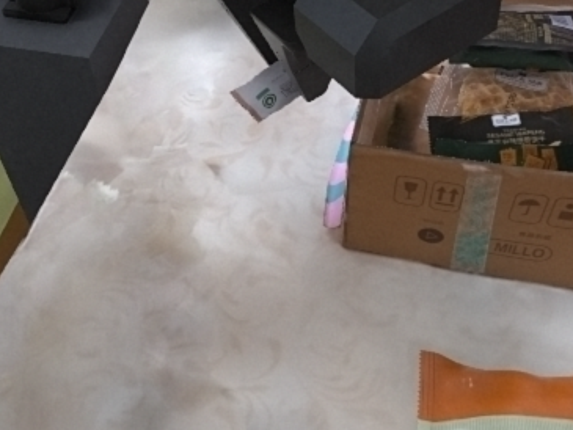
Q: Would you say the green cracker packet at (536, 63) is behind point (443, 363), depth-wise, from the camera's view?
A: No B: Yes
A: B
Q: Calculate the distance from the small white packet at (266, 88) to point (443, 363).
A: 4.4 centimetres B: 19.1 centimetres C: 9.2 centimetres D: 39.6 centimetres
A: B
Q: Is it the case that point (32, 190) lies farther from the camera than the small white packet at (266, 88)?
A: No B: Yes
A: B
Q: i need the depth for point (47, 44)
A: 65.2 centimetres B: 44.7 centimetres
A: A
